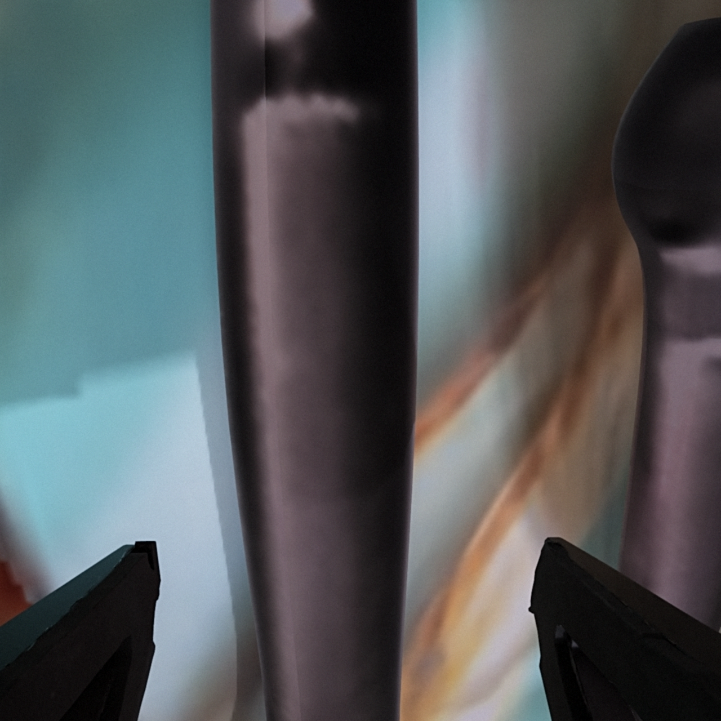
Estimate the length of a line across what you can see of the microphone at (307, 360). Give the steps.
Physical size: about 4.0 cm
Opposite edges: (223, 361), (417, 359)
Size in the image = sqrt((417 - 223)^2 + (361 - 359)^2) = 194 px
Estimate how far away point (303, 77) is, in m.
0.09
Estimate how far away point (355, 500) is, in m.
0.11
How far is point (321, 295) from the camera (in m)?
0.10
